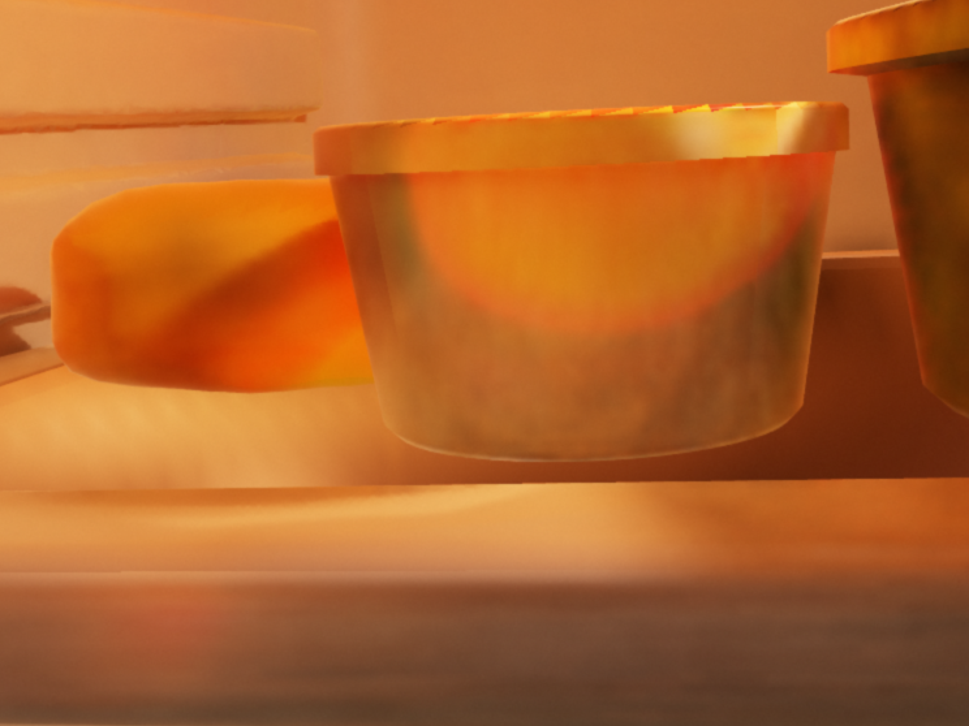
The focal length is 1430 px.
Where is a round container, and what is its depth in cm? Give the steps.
Location: (693, 221)
Endpoints: (355, 296), (820, 273)
Size in the image = √((820 − 355)² + (296 − 273)²) = 466 px
Real size ≈ 6.7 cm
Depth = focal length × real size ÷ size in the image = 1430 × 6.7 ÷ 466 = 20.6 cm
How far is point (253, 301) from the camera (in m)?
0.257
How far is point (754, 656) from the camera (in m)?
0.143
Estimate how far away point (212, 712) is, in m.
0.154
